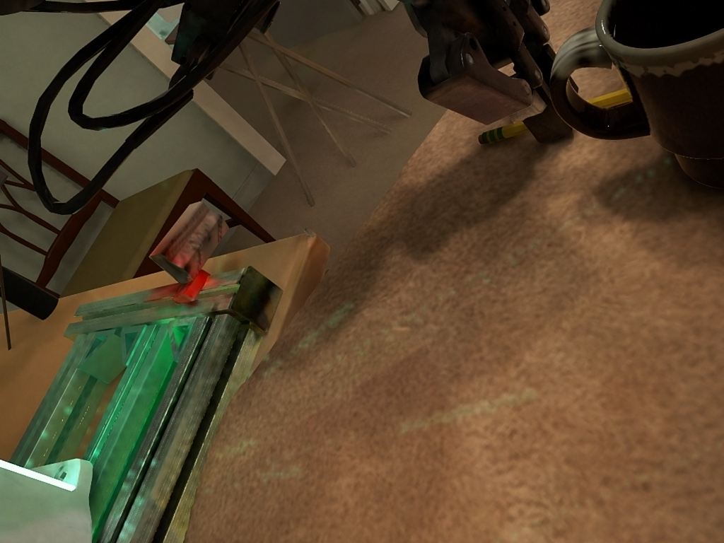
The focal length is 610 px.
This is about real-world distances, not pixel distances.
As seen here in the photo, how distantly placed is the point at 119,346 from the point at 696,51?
20.13 inches

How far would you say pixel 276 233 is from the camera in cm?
215.8

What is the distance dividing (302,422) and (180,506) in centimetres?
11.8

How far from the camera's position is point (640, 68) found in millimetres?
225

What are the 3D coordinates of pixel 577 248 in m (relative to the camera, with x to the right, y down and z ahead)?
(0.105, -0.011, 0.297)

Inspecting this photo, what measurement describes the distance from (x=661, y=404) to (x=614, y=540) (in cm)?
5.3

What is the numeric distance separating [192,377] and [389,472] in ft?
0.63

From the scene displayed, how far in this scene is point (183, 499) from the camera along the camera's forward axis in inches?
15.79

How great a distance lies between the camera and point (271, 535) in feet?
1.04

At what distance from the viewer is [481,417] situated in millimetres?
278

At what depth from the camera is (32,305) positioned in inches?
30.44

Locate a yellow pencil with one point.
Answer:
(491, 138)

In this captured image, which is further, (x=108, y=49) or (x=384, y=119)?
(x=384, y=119)

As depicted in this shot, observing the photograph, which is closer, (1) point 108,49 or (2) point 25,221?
(1) point 108,49

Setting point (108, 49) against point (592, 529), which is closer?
point (592, 529)

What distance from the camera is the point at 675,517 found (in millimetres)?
207

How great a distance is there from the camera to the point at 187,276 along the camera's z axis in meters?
0.49

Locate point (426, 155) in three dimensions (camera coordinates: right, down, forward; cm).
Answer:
(4.5, -8.0, 42.4)
